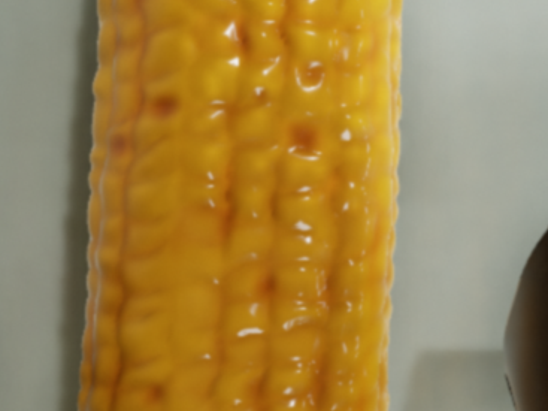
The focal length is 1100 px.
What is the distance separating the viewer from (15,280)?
150 millimetres

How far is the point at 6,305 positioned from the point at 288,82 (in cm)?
6.0

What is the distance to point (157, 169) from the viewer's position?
113 millimetres

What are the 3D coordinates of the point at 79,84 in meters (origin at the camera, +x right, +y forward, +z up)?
(-0.027, 0.150, 0.017)

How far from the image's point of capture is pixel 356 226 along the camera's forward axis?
0.373ft

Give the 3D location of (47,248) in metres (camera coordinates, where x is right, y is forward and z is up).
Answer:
(-0.031, 0.150, -0.006)

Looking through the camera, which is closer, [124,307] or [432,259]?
[124,307]

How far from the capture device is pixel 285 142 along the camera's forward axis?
113mm

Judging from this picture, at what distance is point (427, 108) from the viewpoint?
0.505 ft

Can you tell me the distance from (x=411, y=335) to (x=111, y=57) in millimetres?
62

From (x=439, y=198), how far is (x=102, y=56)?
0.185 ft

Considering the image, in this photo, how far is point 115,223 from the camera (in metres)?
0.116

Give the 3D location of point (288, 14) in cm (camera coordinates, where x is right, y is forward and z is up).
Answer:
(0.1, 11.3, 2.0)

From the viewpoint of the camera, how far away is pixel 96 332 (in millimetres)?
117

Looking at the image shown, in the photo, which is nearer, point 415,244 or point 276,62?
point 276,62

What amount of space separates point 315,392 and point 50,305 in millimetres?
52

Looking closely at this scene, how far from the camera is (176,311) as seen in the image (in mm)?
113

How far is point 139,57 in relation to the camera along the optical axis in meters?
0.115

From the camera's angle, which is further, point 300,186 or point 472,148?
point 472,148
